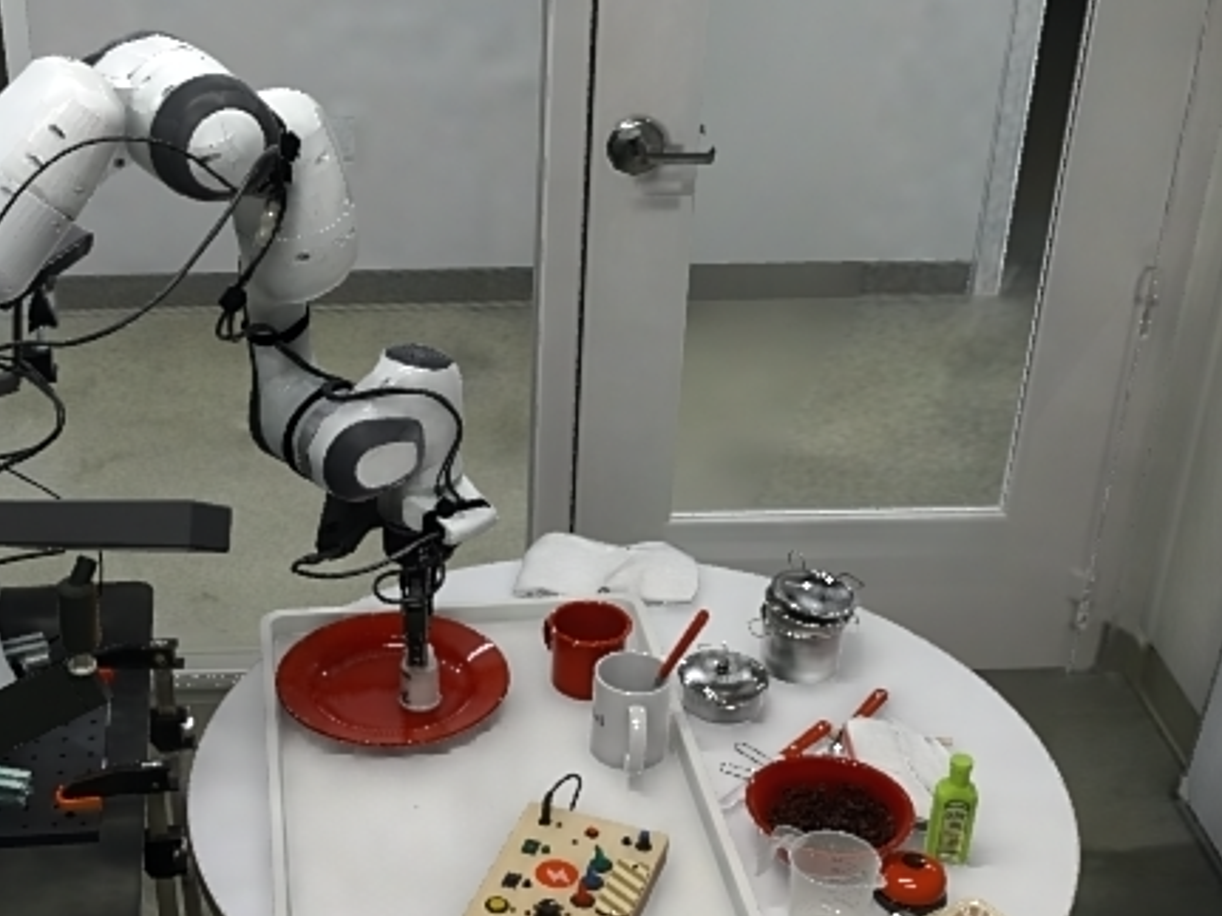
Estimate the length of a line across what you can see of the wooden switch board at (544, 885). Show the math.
Real size ≈ 15.0 cm
Edges: (488, 871), (643, 910)
Size in pixels = sqrt((643 - 488)^2 + (910 - 871)^2) = 160 px
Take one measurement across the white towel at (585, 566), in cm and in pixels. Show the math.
Real size ≈ 21.4 cm
Edges: (521, 562), (697, 575)
Size in pixels = sqrt((697 - 521)^2 + (575 - 562)^2) = 176 px
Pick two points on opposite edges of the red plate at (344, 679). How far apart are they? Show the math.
Real size ≈ 25.8 cm
Edges: (275, 679), (510, 679)
Size in pixels = 510 - 275 = 235 px
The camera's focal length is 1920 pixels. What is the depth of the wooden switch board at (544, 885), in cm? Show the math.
Depth = focal length * real size / size in pixels = 1920 * 15.0 / 160 = 180.0 cm
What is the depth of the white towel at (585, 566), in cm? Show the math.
Depth = focal length * real size / size in pixels = 1920 * 21.4 / 176 = 233.5 cm
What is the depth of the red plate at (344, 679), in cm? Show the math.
Depth = focal length * real size / size in pixels = 1920 * 25.8 / 235 = 210.8 cm
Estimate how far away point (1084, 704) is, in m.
3.40
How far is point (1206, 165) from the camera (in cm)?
297.7
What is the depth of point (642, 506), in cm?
325.9
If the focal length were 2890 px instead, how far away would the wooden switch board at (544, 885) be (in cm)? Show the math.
Depth = focal length * real size / size in pixels = 2890 * 15.0 / 160 = 270.9 cm
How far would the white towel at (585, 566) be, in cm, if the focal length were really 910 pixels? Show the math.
Depth = focal length * real size / size in pixels = 910 * 21.4 / 176 = 110.6 cm
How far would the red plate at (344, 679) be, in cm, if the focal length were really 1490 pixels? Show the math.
Depth = focal length * real size / size in pixels = 1490 * 25.8 / 235 = 163.6 cm
